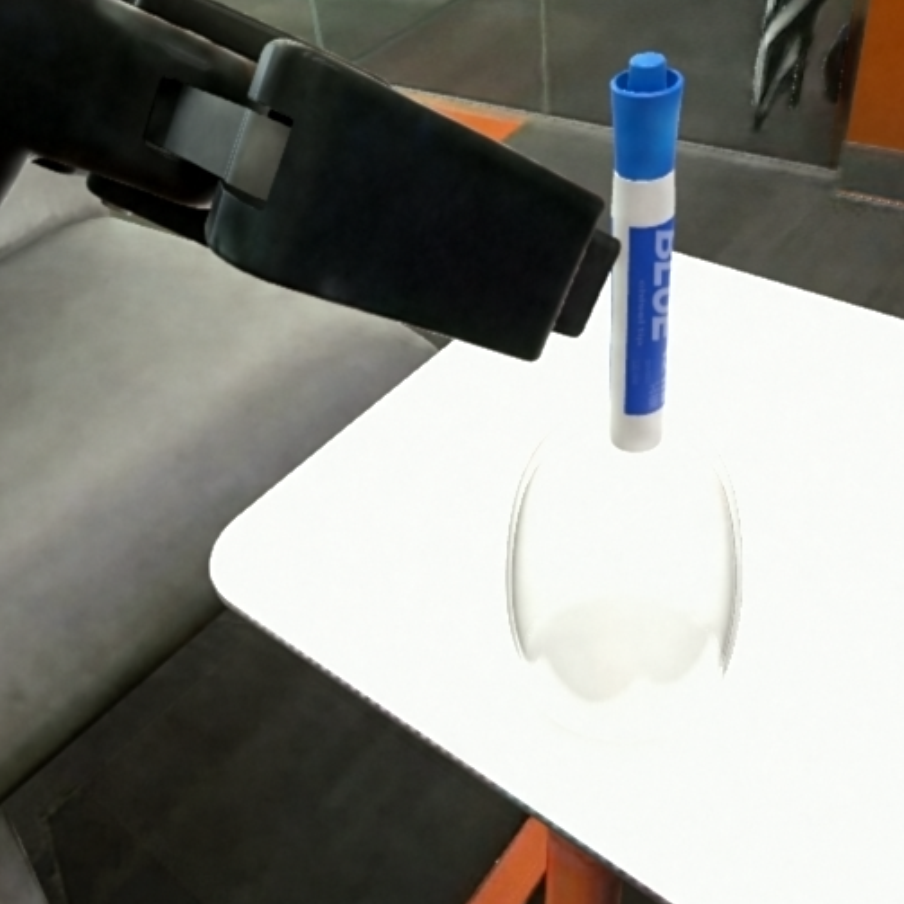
Operator: How much is the width of the clear cup?
A) 3 inches
B) 2 inches
Robot: A
Operator: Along the viewing direction, how far away is the clear cup?
A) 25 inches
B) 13 inches
Robot: B
Operator: What's the range from the camera to the marker @ <628, 378>?
A) 19 inches
B) 12 inches
Robot: B
